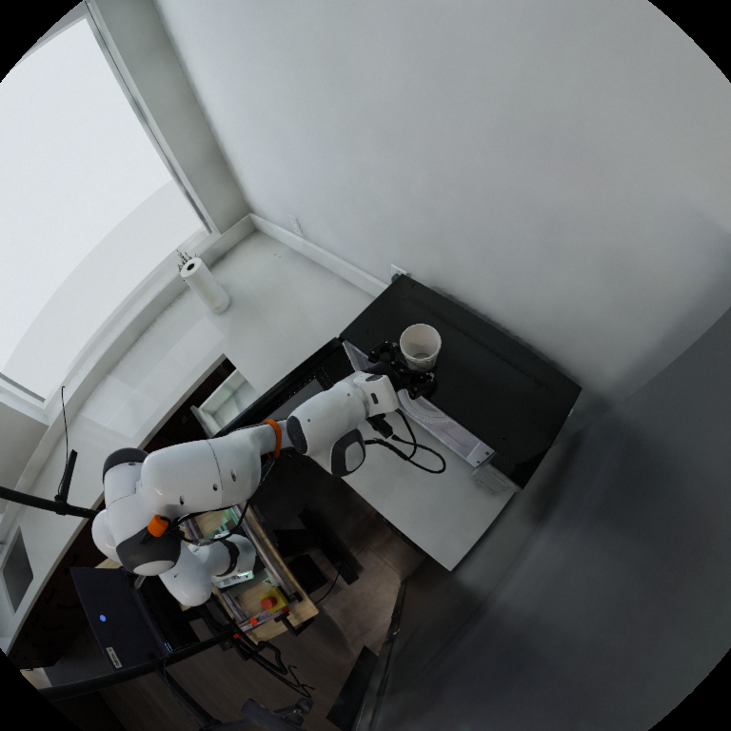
Query: Depth to point <403, 688>, please. Tell me briefly.
Result: Point <403, 688> sits about 334 millimeters away.
Query: What distance separates the white cylinder located at <194, 271> from the camera? Tell me briefly.
Result: Around 1152 millimeters.
Query: Work out how far the paper cup located at <426, 345> is from the camera's viewpoint. Tell me briefly.
Result: 740 millimeters.
Query: From the camera's point of view, which is nearer: point <215, 235> or the emergency stop button located at <268, 599>? Tell me briefly.
Result: the emergency stop button located at <268, 599>
Query: The emergency stop button located at <268, 599> and the paper cup located at <426, 345>: distance? Tell me briefly.
Result: About 842 millimeters, straight-line.
Query: What's farther from the viewpoint: point <362, 208> or point <636, 181>? Tell me briefly.
Result: Point <362, 208> is farther.
Query: From the camera, how far is point <493, 644>? Tell me briefly.
Result: 276 millimeters.
